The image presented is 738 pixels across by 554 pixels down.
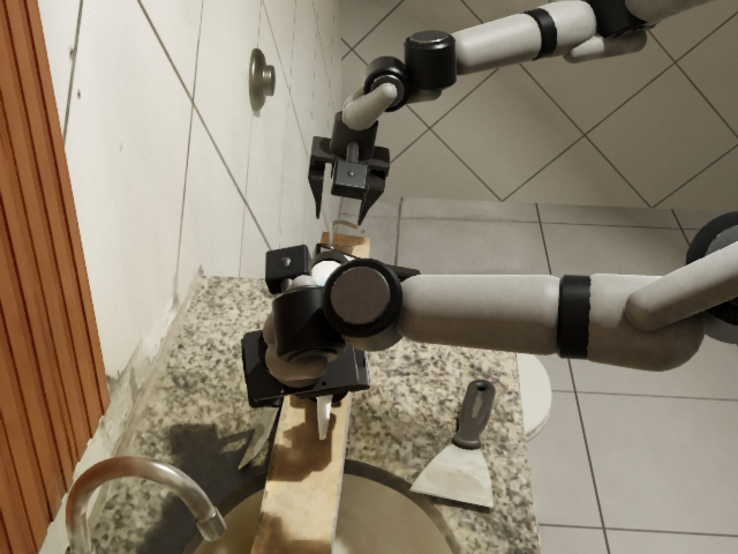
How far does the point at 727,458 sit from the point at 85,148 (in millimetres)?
1951

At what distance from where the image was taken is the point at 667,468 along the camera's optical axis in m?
2.303

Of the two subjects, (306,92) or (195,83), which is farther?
(306,92)

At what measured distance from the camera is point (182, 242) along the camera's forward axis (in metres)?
1.206

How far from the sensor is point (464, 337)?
2.356 feet

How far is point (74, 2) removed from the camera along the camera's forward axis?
0.817 m

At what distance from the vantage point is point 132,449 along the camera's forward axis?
973 millimetres

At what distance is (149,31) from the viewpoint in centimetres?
103.8

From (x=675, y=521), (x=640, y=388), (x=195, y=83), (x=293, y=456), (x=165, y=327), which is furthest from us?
(x=640, y=388)

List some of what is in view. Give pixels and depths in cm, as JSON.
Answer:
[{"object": "white sealant nozzle", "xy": [323, 420], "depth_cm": 93.7}, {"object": "tap spout", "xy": [76, 501], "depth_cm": 72.2}, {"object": "black handled putty knife", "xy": [456, 478], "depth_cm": 93.4}]

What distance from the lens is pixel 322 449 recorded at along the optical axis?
946 millimetres

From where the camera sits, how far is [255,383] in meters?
0.879

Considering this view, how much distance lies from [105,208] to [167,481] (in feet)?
1.035

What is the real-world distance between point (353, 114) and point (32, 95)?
1.689ft

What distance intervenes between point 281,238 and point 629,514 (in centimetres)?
100.7

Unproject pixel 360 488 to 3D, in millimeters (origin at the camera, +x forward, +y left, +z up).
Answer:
(988, 9, -220)

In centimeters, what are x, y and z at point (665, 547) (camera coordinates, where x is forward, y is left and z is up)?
(207.9, -65.1, -59.2)

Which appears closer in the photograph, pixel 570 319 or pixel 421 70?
pixel 570 319
